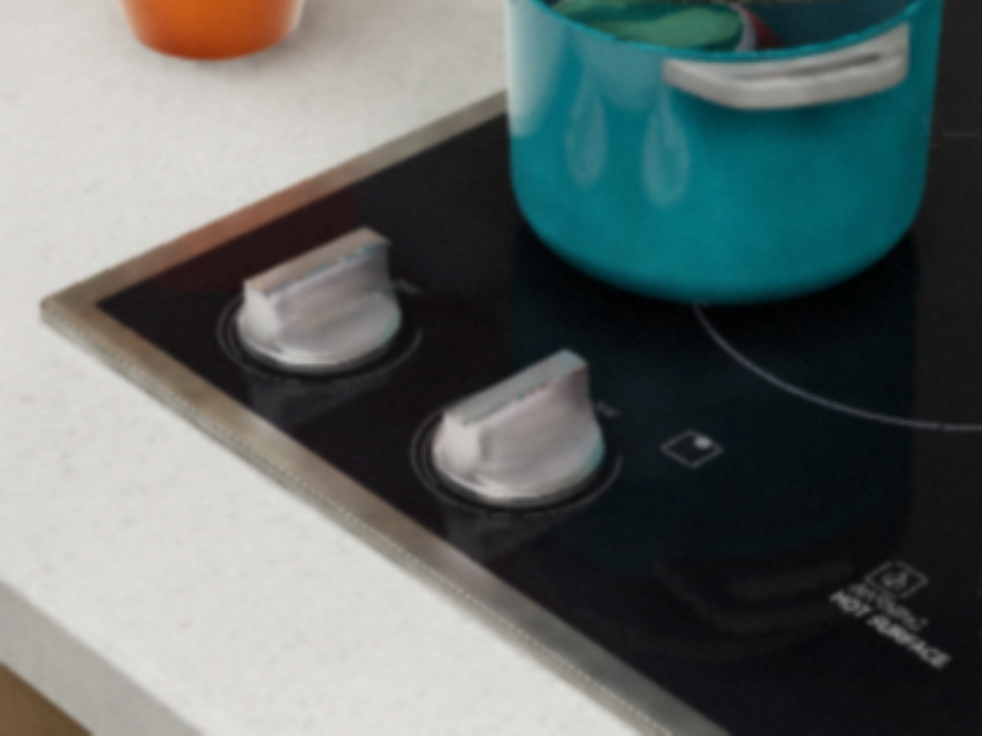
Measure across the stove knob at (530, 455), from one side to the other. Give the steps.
Actual size: about 3.1 cm
Opposite edges: (495, 385), (553, 501)
Size in pixels = sqrt((553 - 495)^2 + (501 - 385)^2) = 130 px
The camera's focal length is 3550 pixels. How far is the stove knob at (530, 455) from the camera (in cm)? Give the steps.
Depth = focal length * actual size / size in pixels = 3550 * 3.1 / 130 = 84.7 cm
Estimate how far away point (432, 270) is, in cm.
92.2
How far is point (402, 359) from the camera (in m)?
0.888
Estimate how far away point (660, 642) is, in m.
0.797
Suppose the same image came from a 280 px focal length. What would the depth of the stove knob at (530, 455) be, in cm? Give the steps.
Depth = focal length * actual size / size in pixels = 280 * 3.1 / 130 = 6.7 cm
